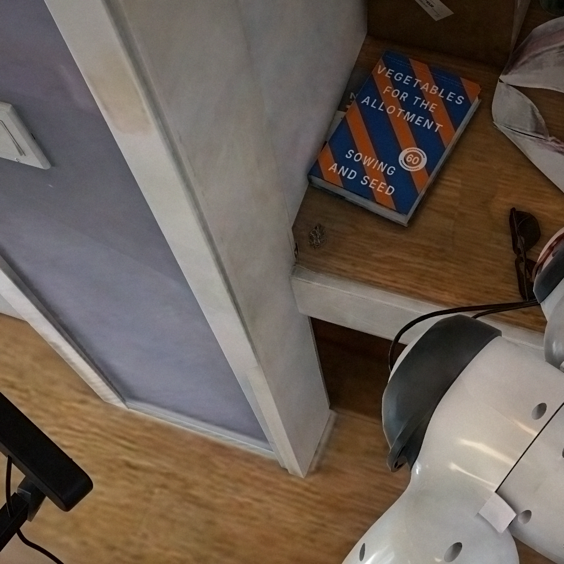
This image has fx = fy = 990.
Camera-to-sunglasses at pixel (529,228) range? A rough figure will do. Answer in a sentence.
=> The estimated depth of the sunglasses at pixel (529,228) from the camera is 136 cm.
Compute the depth of the book at pixel (379,164) in camera coordinates. A rough figure will do. Answer in a sentence.
=> In this image, the depth of the book at pixel (379,164) is roughly 139 cm.
Distance from the crumpled white sheet at pixel (537,64) to the book at pixel (379,164)? A rough figure will do. Answer in a sentence.
=> From the book at pixel (379,164) to the crumpled white sheet at pixel (537,64) it is 28 cm.
distance camera the crumpled white sheet at pixel (537,64)
A rough figure will do. Answer in a sentence.
=> The depth of the crumpled white sheet at pixel (537,64) is 143 cm.
From the camera, how far is the paper clips at pixel (315,236)? A rough figure will do. Answer in a sentence.
=> The camera sees the paper clips at pixel (315,236) at a depth of 138 cm.
Find which of the spot at pixel (86,201) and the spot at pixel (23,538) lies farther from the camera. Answer in a sentence.
=> For the spot at pixel (86,201) versus the spot at pixel (23,538), the deeper object is the spot at pixel (86,201).
If I drew a straight line from the sunglasses at pixel (529,228) to the paper clips at pixel (315,236), how long would it be? A rough figure will do. Answer in a sentence.
=> The estimated distance from the paper clips at pixel (315,236) to the sunglasses at pixel (529,228) is 29 cm.
